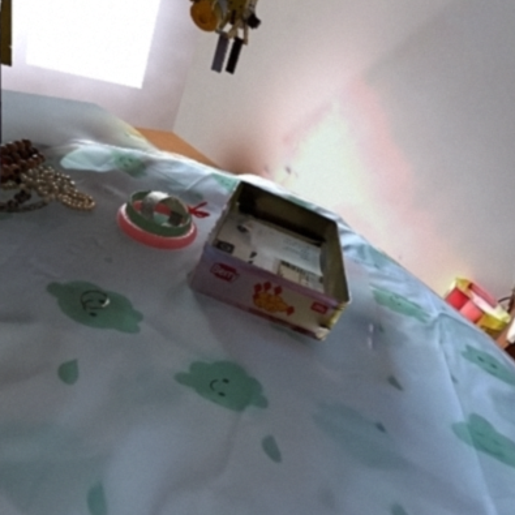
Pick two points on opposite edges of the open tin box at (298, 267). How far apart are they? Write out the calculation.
Actual size ≈ 15.8 cm
Opposite edges: (209, 232), (349, 287)
Size in pixels = √((349 − 209)² + (287 − 232)²) = 150 px
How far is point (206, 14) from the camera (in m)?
0.90
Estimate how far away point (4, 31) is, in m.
0.15
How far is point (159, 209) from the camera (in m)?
0.42
